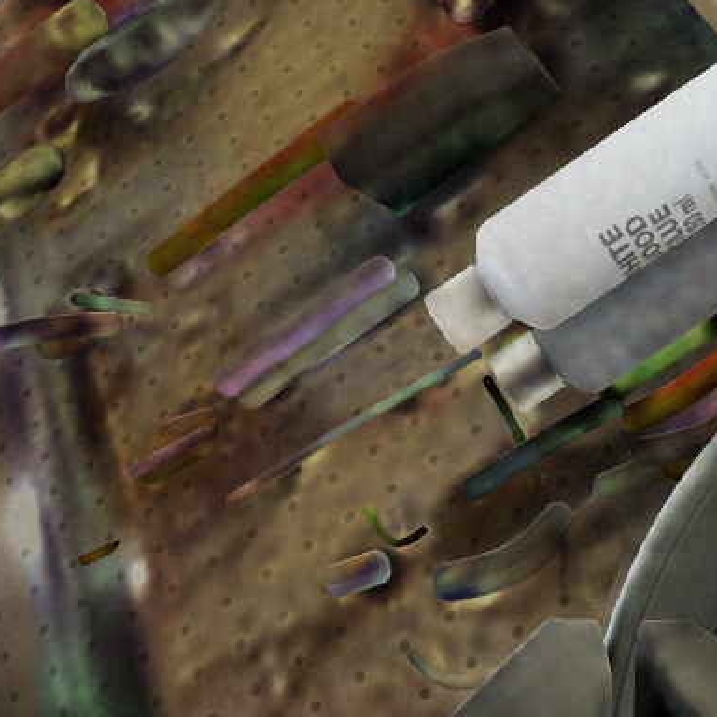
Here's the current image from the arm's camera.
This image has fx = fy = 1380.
distance, fingertips to the wood glue bottle at (676,154) ... 17 inches
